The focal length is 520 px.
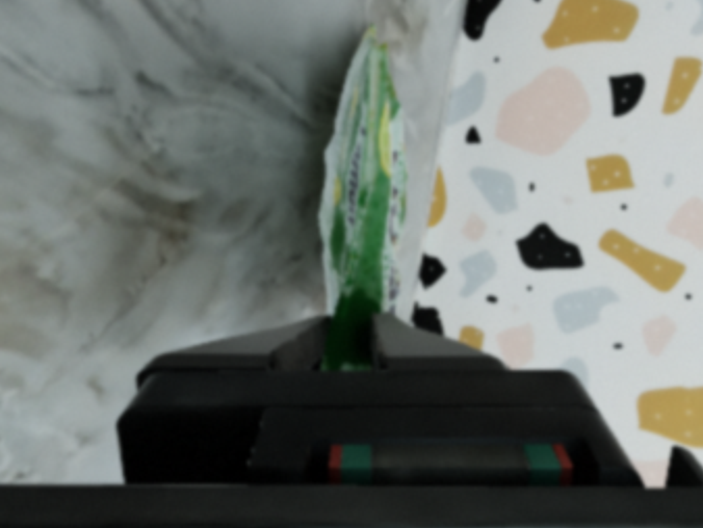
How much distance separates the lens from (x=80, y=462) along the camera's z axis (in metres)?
0.19

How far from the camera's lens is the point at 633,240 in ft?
1.04

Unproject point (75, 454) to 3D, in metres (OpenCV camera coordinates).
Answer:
(-0.091, 0.061, 0.188)

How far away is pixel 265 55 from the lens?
0.20 metres

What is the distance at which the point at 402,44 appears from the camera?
26.9 centimetres

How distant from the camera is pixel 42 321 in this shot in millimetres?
163

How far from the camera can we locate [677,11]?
0.902 ft

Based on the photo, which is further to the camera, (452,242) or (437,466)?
(452,242)

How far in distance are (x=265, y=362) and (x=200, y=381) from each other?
10 mm

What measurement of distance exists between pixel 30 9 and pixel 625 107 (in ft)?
1.00

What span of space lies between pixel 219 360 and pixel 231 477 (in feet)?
0.06

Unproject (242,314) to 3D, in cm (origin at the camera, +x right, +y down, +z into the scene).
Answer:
(-4.6, 2.0, 23.3)

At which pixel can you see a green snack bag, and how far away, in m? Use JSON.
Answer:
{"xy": [365, 289], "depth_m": 0.143}

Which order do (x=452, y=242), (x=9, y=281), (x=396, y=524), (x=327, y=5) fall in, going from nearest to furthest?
(x=396, y=524) → (x=9, y=281) → (x=327, y=5) → (x=452, y=242)

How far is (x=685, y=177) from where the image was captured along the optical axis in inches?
11.54

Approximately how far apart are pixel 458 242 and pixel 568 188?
0.09 m

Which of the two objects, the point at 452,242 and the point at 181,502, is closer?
the point at 181,502

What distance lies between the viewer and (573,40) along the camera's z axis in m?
0.31
